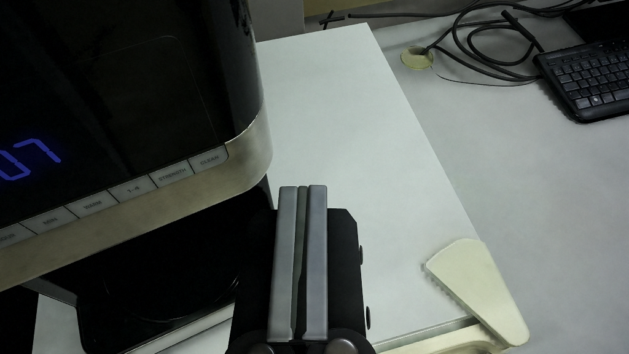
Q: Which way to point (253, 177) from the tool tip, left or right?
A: left
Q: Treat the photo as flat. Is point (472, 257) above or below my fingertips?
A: below
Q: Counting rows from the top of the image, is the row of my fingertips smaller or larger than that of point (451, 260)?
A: smaller
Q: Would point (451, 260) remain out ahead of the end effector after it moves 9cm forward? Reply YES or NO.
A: YES
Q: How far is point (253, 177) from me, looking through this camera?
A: about 19.2cm
